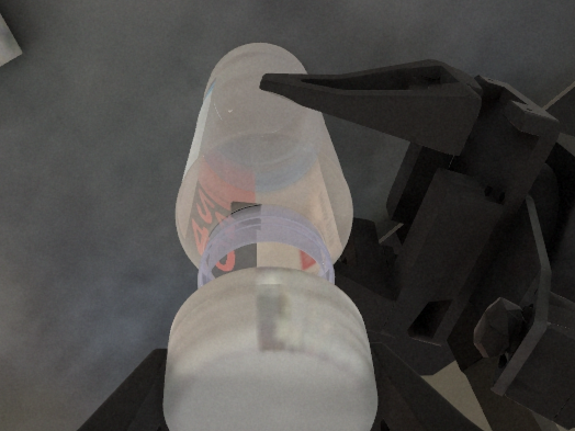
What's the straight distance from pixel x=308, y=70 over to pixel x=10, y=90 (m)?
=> 0.170 metres
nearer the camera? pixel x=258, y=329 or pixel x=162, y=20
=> pixel x=258, y=329
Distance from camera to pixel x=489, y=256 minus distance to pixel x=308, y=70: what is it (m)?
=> -0.101 metres
